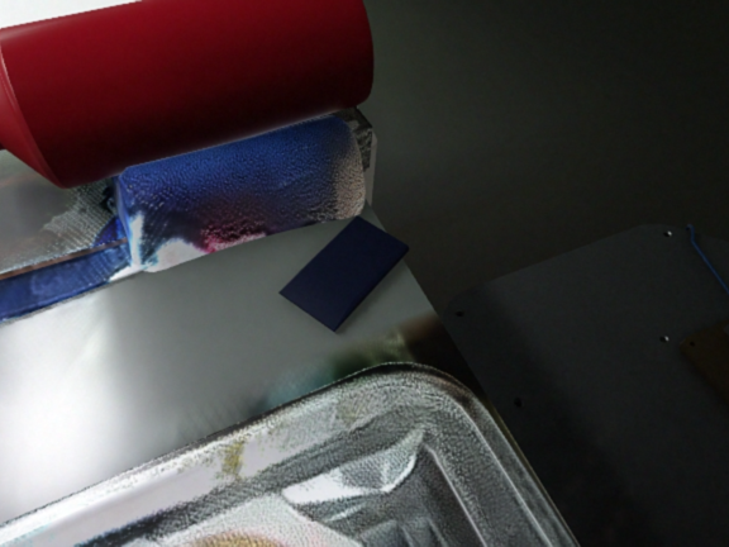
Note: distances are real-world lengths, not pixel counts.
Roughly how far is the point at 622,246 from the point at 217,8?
29.25 inches

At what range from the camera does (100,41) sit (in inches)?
9.34

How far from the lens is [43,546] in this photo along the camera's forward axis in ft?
0.630

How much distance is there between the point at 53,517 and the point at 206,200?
150 millimetres

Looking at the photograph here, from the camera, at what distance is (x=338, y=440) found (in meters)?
0.230

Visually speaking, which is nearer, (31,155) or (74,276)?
(31,155)

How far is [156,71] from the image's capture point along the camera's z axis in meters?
0.243

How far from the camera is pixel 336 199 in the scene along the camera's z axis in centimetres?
29.7

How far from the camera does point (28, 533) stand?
18.9cm

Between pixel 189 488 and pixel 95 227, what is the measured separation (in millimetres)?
153

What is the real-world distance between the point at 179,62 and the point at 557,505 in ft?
1.930

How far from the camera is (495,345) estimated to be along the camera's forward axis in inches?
28.63

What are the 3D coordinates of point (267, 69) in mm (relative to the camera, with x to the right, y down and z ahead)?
(-47, -98, 260)

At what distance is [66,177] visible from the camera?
256mm

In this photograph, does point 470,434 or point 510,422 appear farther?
point 510,422

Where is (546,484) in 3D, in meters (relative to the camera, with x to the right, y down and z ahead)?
(0.203, 0.236, 0.627)

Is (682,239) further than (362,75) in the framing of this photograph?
Yes
